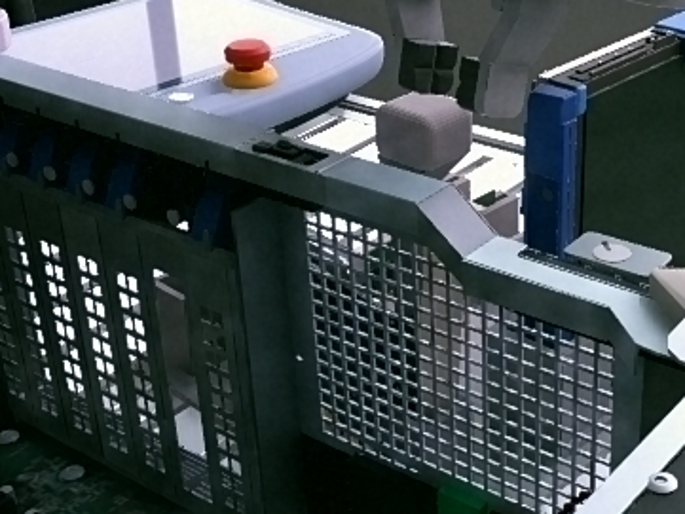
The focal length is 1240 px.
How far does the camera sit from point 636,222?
0.497 metres

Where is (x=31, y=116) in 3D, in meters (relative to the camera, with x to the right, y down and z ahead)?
(-0.106, -0.048, 0.433)

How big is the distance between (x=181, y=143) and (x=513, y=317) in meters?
0.180

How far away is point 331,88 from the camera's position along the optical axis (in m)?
0.818

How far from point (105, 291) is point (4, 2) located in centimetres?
137.9

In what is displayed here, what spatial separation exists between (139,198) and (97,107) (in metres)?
0.032

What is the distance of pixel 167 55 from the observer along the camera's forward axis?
2.805 feet

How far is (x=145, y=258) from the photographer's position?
16.34 inches

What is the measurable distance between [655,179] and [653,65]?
49 millimetres

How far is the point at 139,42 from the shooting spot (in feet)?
2.899

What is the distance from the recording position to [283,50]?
33.61 inches

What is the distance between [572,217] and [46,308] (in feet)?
0.649

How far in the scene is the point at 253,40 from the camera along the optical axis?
799mm

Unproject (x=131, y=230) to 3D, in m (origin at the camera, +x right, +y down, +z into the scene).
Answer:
(-0.068, -0.009, 0.411)

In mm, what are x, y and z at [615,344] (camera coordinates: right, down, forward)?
(67, 21, 300)

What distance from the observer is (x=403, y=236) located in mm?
361

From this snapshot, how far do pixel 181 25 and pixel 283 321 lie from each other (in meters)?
0.548

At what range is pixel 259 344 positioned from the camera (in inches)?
15.85
